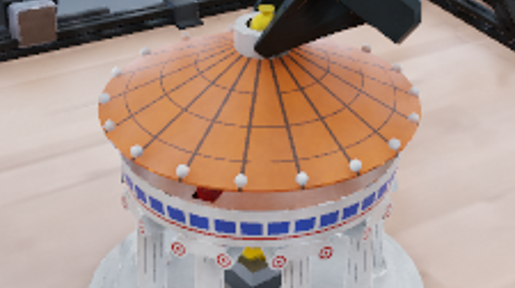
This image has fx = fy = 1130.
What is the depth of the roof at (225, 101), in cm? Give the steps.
Actual size ~ 20.5 cm
Endpoints: (98, 101), (421, 101)
Apparent size = 421 - 98 = 323 px
Depth = focal length * actual size / apparent size = 1130 * 20.5 / 323 = 71.7 cm
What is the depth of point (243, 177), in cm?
63.7
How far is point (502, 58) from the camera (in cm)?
117.5
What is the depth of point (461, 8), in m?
1.247
